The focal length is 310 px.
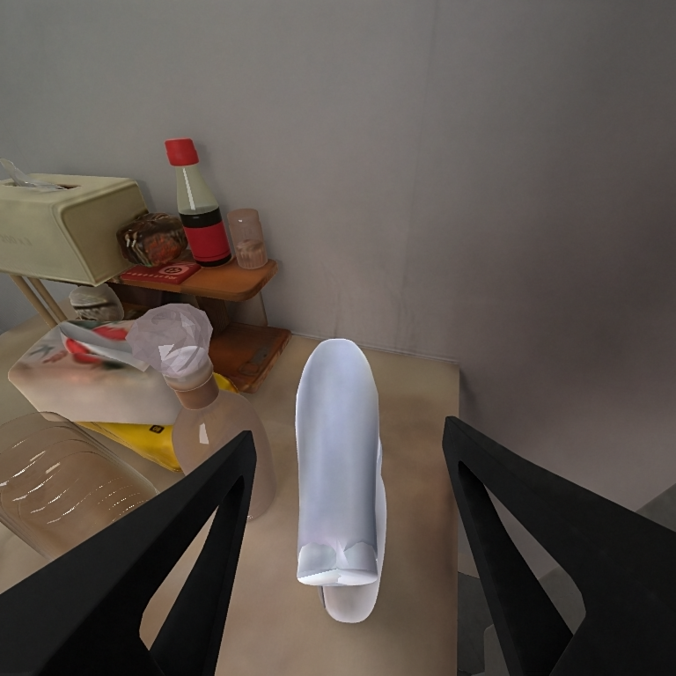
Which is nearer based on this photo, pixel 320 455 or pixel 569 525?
pixel 569 525

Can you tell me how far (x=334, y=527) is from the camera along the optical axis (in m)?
0.071

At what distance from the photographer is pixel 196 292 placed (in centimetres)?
39.8

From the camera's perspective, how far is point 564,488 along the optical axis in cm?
6.2

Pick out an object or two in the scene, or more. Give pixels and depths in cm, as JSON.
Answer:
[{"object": "dark sauce bottle", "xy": [192, 189], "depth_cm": 37.8}, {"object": "flat red packet", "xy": [179, 274], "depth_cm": 41.0}, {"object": "small translucent jar", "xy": [247, 238], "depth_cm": 40.2}]

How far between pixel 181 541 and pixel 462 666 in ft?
2.676

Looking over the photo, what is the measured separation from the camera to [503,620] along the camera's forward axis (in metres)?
0.076

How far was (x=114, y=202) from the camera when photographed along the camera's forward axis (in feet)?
1.326

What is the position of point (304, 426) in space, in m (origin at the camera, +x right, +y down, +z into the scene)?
(-0.011, 0.028, 0.099)

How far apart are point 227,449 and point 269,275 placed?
35.7cm

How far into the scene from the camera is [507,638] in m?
0.074

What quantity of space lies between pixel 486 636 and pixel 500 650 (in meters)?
0.043

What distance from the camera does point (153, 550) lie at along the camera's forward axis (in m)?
0.056

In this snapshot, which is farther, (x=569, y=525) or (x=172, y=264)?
(x=172, y=264)

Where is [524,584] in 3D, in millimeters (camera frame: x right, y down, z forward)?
(47, 62, 78)

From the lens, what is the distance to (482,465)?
0.081 meters

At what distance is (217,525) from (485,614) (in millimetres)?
820

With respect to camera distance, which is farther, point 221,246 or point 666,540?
point 221,246
